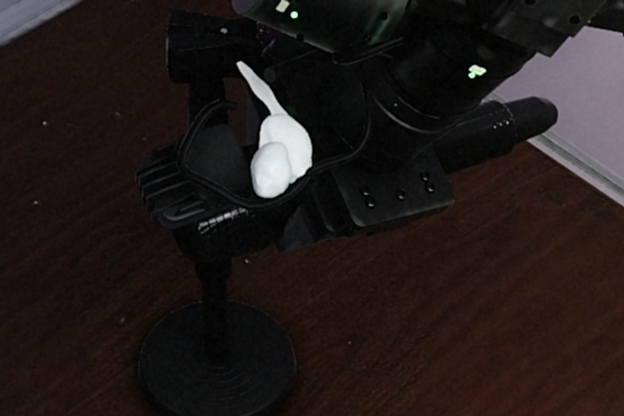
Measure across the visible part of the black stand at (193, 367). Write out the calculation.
Actual size ≈ 10.9 cm
Endpoints: (146, 402), (268, 314)
Size in pixels = sqrt((268 - 146)^2 + (402 - 314)^2) = 150 px
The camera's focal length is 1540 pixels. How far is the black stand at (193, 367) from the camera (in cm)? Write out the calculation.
Distance = focal length * actual size / size in pixels = 1540 * 10.9 / 150 = 111.9 cm
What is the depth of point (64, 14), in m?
1.331
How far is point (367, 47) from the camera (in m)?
0.639
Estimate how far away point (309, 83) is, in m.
0.727
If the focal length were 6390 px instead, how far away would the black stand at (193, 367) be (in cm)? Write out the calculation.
Distance = focal length * actual size / size in pixels = 6390 * 10.9 / 150 = 464.3 cm
